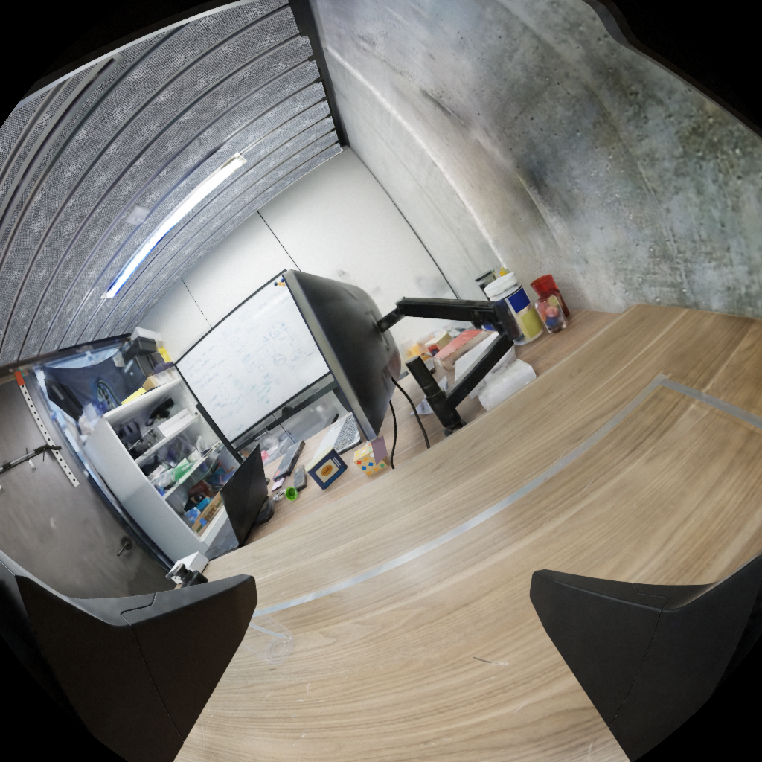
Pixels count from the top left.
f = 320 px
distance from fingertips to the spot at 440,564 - 32.3 cm.
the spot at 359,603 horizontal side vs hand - Left.
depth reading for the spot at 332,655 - 28.3 cm.
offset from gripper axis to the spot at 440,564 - 7.1 cm to the right and 12.4 cm down.
